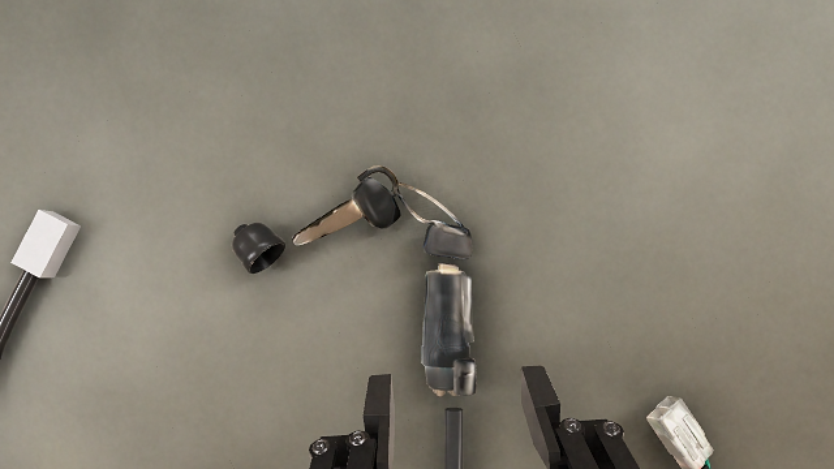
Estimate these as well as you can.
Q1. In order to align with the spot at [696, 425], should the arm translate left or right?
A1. Right.

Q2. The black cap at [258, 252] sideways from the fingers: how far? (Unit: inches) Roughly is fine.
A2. Left 3 inches.

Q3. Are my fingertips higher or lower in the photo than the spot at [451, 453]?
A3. Higher.

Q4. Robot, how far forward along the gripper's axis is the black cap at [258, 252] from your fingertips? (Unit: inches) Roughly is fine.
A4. About 2 inches.

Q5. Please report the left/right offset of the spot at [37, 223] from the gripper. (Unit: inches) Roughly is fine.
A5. Left 7 inches.

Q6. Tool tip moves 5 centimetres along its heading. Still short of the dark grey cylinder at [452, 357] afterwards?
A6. No.

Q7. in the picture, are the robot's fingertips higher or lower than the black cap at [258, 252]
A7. Lower.

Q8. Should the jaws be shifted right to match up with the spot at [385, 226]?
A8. No.

